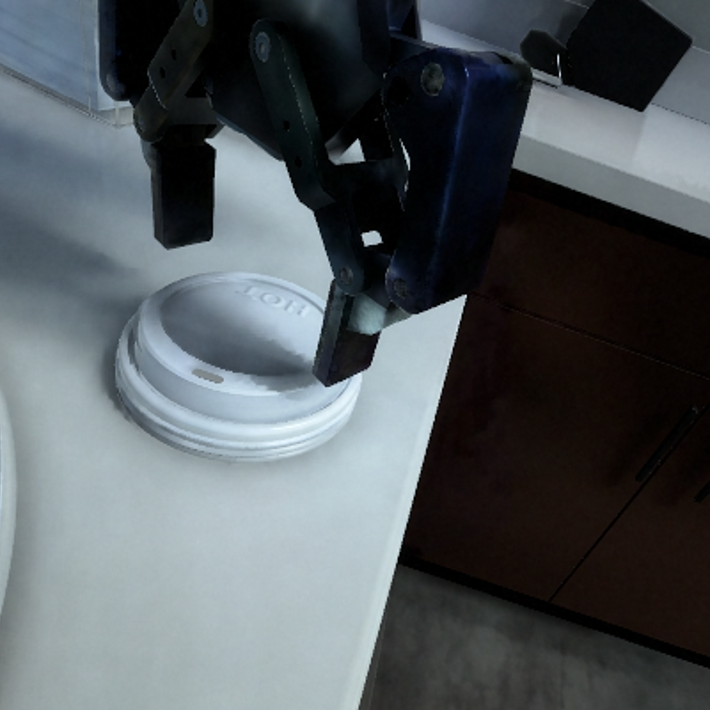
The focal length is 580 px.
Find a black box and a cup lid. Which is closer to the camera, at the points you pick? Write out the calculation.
Black box: at (616, 34), depth ≈ 92.0 cm
Cup lid: at (231, 336), depth ≈ 21.2 cm
Comparison: 21.2 < 92.0
Answer: cup lid
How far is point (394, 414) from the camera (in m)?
0.24
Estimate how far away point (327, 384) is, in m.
0.18
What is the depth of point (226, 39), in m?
0.15
